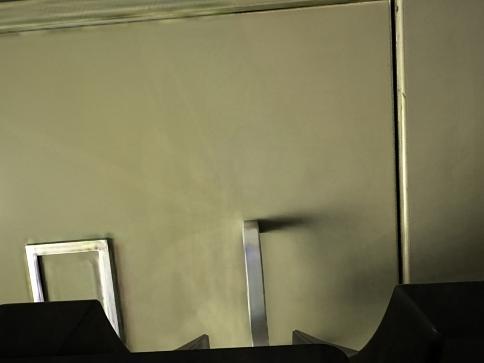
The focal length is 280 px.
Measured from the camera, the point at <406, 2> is 160 millimetres away.
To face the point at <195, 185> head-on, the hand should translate 33 millimetres left and 64 millimetres up.
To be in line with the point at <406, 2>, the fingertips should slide 91 millimetres right.
